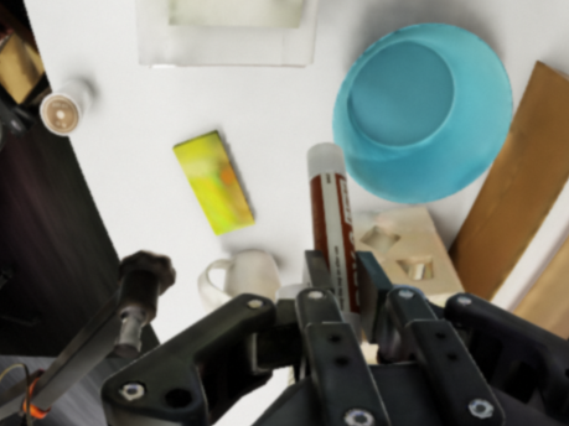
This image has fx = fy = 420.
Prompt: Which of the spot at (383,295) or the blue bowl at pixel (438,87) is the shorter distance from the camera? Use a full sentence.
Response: Of the two, the spot at (383,295) and the blue bowl at pixel (438,87), the one nearest the camera is the spot at (383,295).

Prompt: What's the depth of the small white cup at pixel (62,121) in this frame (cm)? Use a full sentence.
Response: As far as I can tell, the small white cup at pixel (62,121) is 35.9 centimeters from the camera.

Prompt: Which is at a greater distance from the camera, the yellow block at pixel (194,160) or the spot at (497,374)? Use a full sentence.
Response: Ranking the yellow block at pixel (194,160) and the spot at (497,374) by depth, the farther comes out as the yellow block at pixel (194,160).

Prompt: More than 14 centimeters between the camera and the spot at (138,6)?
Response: yes

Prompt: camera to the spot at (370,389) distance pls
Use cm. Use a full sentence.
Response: As far as I can tell, the spot at (370,389) is 7.7 centimeters from the camera.

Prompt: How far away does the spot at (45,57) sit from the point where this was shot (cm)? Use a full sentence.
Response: The z-distance from the camera to the spot at (45,57) is 36.0 centimeters.

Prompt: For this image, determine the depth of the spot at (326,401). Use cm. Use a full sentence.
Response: The distance between the camera and the spot at (326,401) comes out to 7.4 centimeters.

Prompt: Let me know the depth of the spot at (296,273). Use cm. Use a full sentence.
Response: The depth of the spot at (296,273) is 55.6 centimeters.

